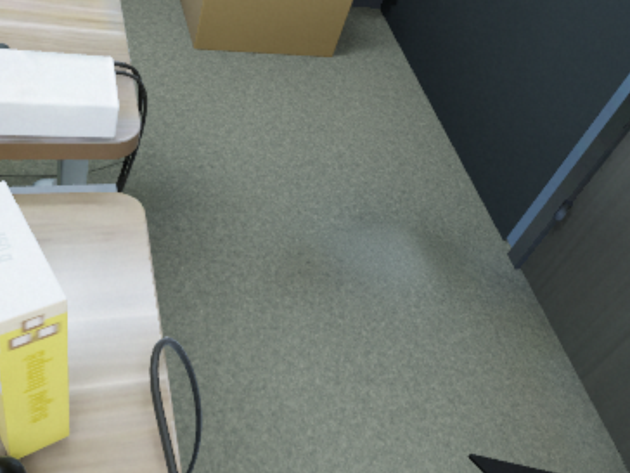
[request] depth of the white power strip box at (19, 97)
[1] 33.6 cm
[2] 8.8 cm
[3] 17.2 cm
[4] 65.7 cm
[reply] 4
[request] I need to know which is nearer the camera, the spot at pixel (239, 278) or the spot at pixel (30, 6).
[1] the spot at pixel (239, 278)
[2] the spot at pixel (30, 6)
[reply] 2
[request] Estimate how far from the lens the spot at pixel (347, 158) is.
[1] 98.6 cm
[2] 444.4 cm
[3] 209.3 cm
[4] 943.6 cm
[reply] 3
